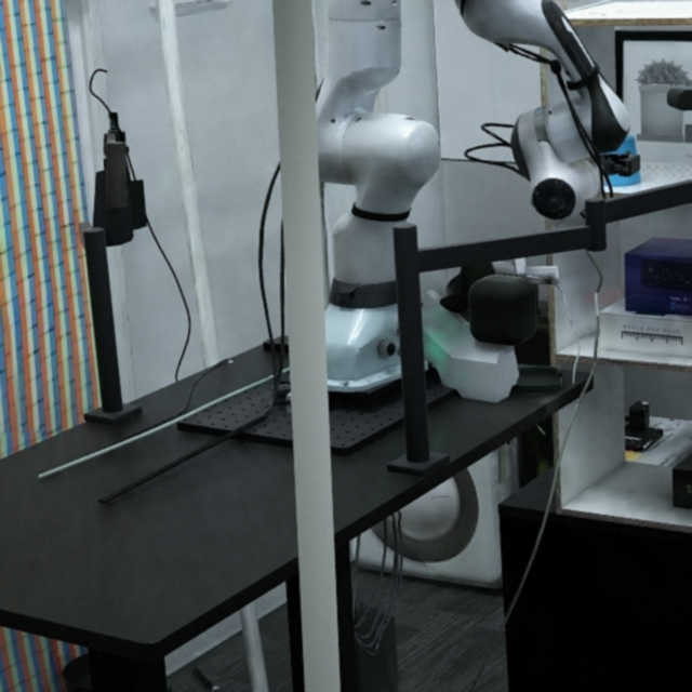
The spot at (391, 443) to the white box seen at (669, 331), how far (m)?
0.83 metres
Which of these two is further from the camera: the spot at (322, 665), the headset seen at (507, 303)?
The headset seen at (507, 303)
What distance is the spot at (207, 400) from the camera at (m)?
2.92 metres
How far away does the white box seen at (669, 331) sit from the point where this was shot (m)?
3.32 metres
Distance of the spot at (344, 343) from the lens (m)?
2.80 metres
